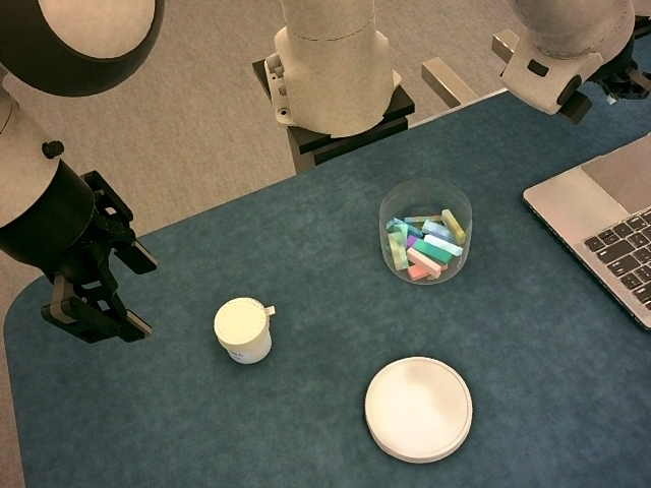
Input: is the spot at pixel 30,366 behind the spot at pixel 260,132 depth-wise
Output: no
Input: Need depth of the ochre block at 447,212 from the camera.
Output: 0.707 meters
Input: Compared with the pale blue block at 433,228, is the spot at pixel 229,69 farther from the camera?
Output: yes
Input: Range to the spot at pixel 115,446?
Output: 0.619 meters
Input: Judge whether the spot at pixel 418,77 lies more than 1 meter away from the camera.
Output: yes
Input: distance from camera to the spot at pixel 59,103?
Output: 2.185 meters
